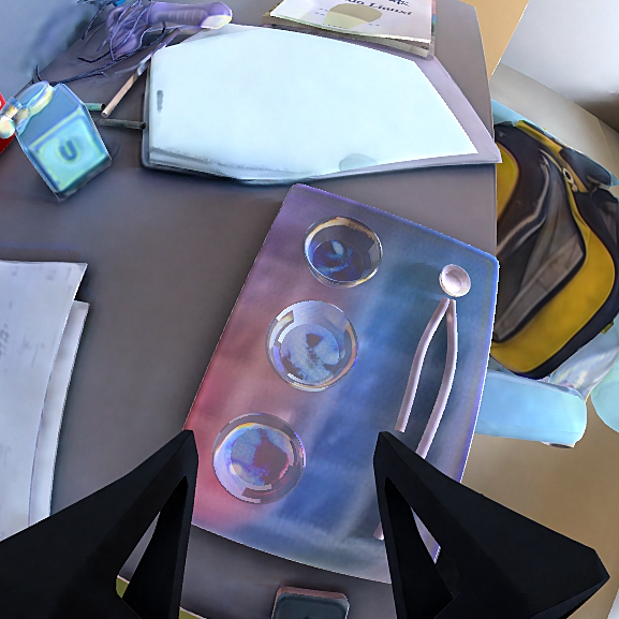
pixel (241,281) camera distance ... 8.3 inches
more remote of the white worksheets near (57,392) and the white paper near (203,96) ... the white paper
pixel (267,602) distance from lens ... 5.7 inches
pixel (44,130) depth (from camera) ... 6.6 inches
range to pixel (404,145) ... 10.0 inches
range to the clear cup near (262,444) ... 6.1 inches
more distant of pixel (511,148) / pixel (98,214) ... pixel (511,148)
